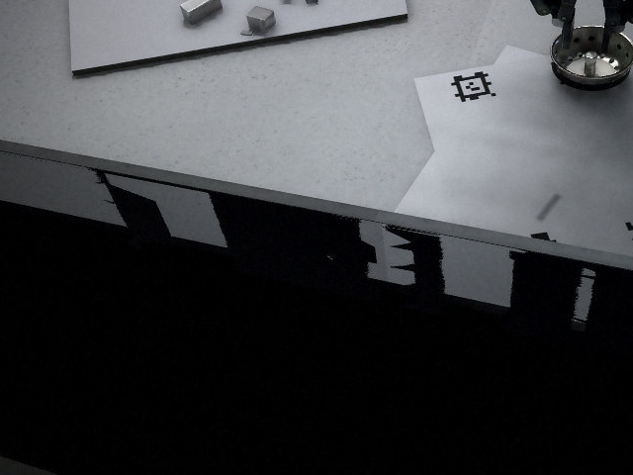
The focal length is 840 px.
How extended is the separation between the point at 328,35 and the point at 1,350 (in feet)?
2.152

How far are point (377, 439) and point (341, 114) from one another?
0.390 meters

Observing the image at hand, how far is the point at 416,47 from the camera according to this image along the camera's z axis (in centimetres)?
91.2

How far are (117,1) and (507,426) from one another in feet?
2.201

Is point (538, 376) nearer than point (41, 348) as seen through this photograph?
Yes

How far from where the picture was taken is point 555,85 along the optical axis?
0.844 meters

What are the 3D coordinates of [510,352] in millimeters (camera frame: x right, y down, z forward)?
(172, 102, 742)

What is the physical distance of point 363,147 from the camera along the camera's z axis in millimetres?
830

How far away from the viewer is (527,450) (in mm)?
881

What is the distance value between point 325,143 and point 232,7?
10.01 inches

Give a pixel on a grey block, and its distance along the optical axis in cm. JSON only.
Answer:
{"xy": [263, 22], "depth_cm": 93.9}

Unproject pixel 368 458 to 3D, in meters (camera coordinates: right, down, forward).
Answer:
(0.065, 0.276, 1.049)

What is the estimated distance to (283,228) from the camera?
2.258ft

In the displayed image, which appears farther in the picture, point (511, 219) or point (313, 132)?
point (313, 132)

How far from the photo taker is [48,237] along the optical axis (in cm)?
87.6

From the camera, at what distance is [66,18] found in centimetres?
103.5

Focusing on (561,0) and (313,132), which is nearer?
(561,0)

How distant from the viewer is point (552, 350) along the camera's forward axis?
2.352 ft
